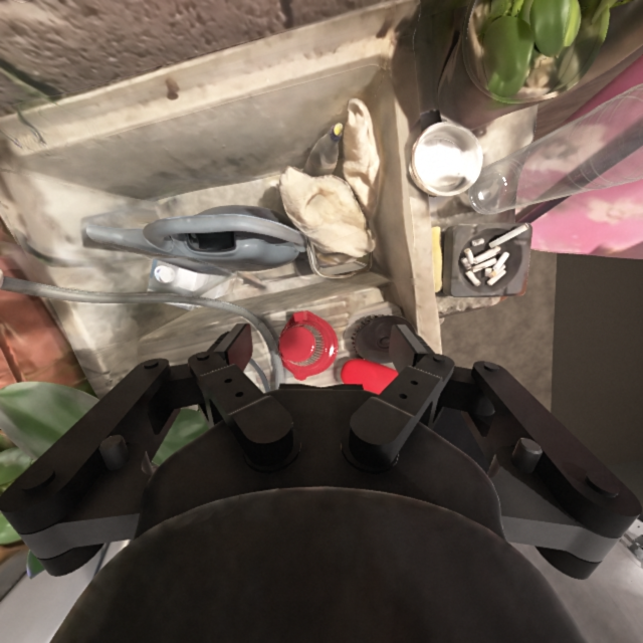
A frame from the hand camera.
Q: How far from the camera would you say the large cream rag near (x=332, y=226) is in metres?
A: About 0.395 meters
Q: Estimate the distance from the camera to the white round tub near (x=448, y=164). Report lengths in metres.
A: About 0.288 meters
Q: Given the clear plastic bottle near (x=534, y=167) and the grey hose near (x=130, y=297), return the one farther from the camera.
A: The grey hose
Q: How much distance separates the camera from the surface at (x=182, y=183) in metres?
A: About 0.486 meters
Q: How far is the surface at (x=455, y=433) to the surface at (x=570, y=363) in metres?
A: About 1.394 meters
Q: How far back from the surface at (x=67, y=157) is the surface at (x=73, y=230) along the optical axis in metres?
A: About 0.052 meters
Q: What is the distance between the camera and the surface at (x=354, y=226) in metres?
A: About 0.401 meters
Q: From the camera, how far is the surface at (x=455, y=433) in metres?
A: About 0.533 meters
